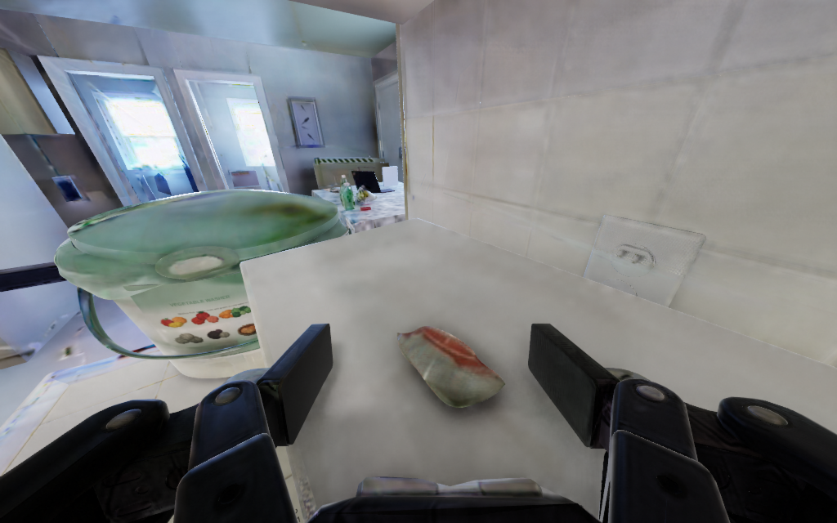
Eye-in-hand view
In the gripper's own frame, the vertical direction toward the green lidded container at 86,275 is down.
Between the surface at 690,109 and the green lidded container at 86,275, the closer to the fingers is the surface at 690,109.
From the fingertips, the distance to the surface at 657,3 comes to 28.3 cm.
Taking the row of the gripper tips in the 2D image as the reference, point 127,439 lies below it.
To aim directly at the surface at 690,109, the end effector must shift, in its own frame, up.
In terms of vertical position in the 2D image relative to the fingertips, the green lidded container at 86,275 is further up.
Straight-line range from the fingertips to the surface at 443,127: 38.4 cm.
